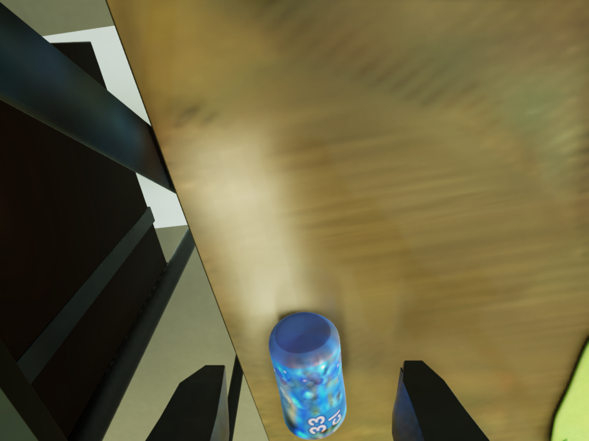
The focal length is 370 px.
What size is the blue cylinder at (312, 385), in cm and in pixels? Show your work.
Real size ≈ 3.9 cm
Opposite edges: (298, 312), (323, 437)
Size in pixels = √((323 − 298)² + (437 − 312)²) = 127 px
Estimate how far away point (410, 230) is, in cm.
10.6
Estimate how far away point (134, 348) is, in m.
0.48
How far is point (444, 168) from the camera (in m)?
0.10
